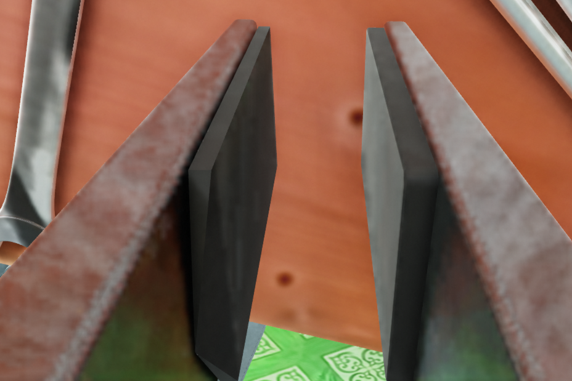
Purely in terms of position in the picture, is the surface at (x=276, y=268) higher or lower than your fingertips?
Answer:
Lower
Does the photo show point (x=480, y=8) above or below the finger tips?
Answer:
Above
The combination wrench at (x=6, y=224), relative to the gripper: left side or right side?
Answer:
Left
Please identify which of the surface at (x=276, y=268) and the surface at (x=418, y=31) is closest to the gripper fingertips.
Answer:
The surface at (x=418, y=31)
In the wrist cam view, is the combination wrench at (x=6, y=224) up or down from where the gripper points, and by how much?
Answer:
Down 5.1 cm
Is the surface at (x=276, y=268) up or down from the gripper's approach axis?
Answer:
Down
